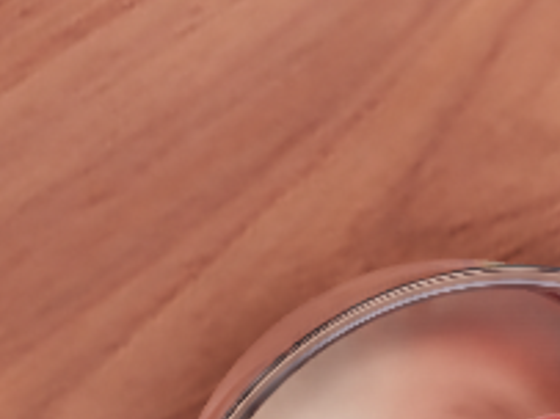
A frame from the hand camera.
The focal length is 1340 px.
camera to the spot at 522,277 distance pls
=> 187 mm
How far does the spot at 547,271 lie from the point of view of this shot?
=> 187 mm
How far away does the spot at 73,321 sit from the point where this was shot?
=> 237 mm
